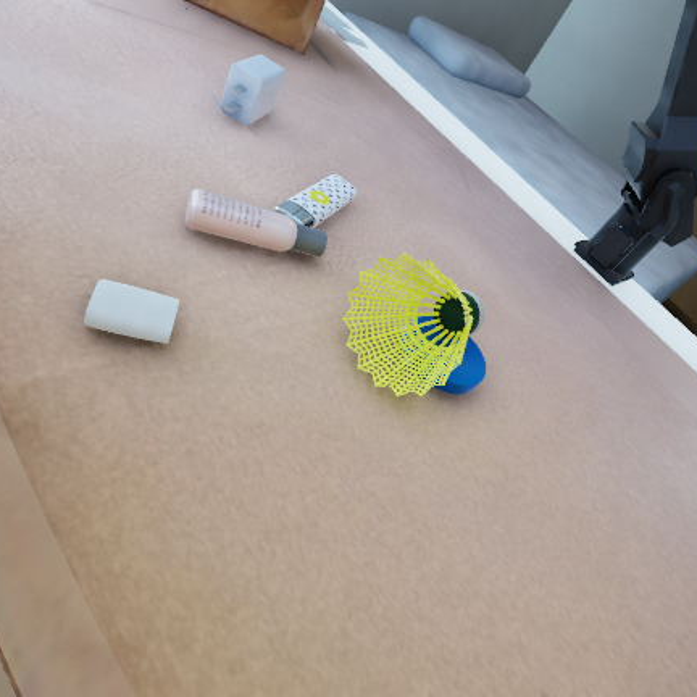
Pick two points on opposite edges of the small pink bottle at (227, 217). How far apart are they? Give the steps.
Actual size ≈ 5.6 cm
Edges: (187, 206), (295, 238)
Size in the image = √((295 − 187)² + (238 − 206)²) = 113 px
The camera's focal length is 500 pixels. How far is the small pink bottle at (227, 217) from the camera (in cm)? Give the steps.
Distance = focal length × actual size ÷ size in the image = 500 × 5.6 ÷ 113 = 24.8 cm
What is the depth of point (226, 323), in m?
0.229
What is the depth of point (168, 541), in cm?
15.6
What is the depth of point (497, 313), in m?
0.368
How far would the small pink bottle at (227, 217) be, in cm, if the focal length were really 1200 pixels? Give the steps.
Distance = focal length × actual size ÷ size in the image = 1200 × 5.6 ÷ 113 = 59.5 cm
